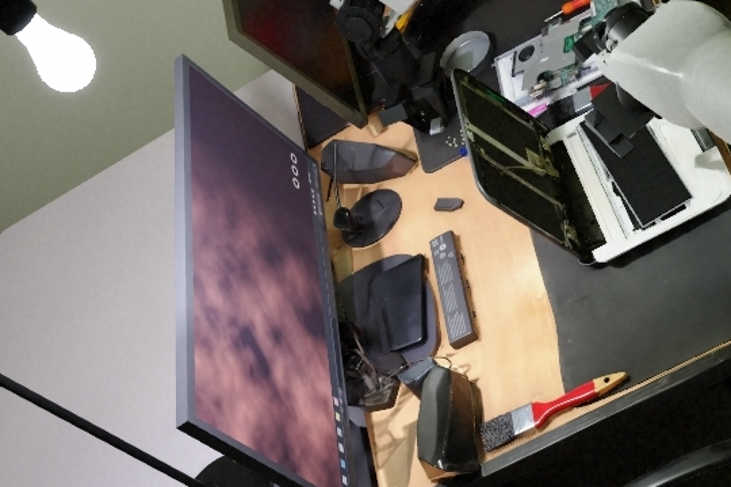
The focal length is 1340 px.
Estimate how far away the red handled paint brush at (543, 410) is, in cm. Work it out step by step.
Real span: about 19.6 cm
Endpoints: (482, 439), (625, 372)
Span in the image = sqrt((625 - 482)^2 + (439 - 372)^2) = 158 px
Distance from the camera = focal length * real span / span in the image = 1340 * 19.6 / 158 = 166.2 cm
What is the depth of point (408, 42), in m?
2.190
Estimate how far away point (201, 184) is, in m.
1.690
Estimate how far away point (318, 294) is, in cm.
179.1
